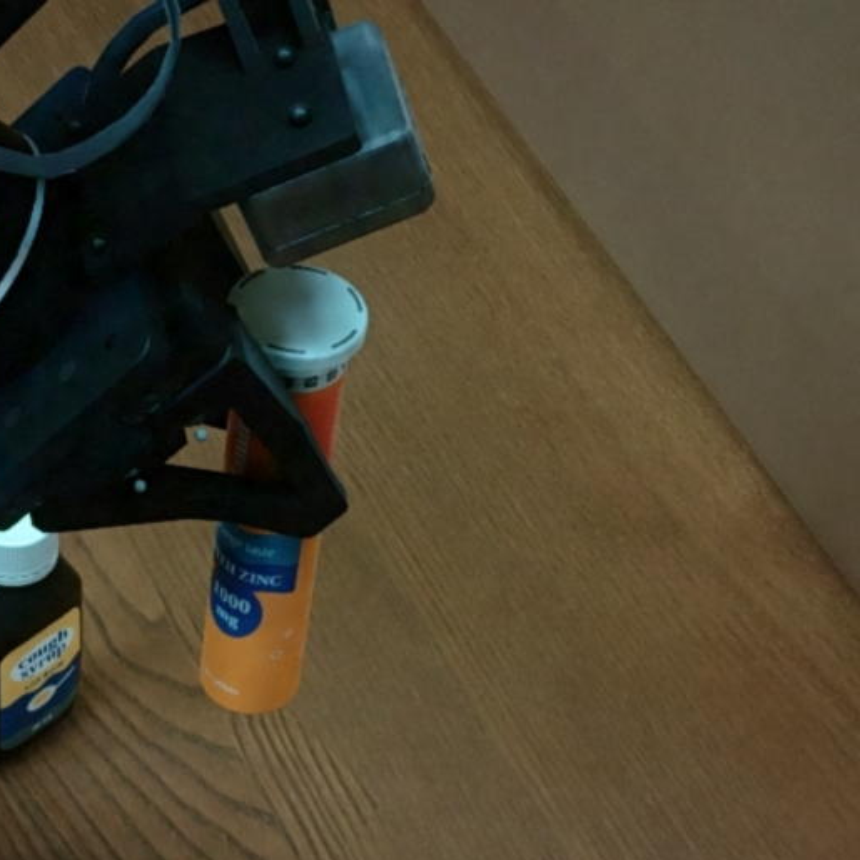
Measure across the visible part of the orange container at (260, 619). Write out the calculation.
Actual size ≈ 2.7 cm
Edge pixels: (207, 614), (307, 625)
Apparent size = √((307 − 207)² + (625 − 614)²) = 101 px
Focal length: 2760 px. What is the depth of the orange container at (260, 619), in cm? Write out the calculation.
Depth = focal length × actual size ÷ apparent size = 2760 × 2.7 ÷ 101 = 73.8 cm
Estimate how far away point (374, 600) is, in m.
1.040
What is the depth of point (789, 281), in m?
1.059
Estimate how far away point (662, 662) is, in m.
1.032
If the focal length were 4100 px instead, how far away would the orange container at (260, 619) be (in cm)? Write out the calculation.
Depth = focal length × actual size ÷ apparent size = 4100 × 2.7 ÷ 101 = 109.6 cm
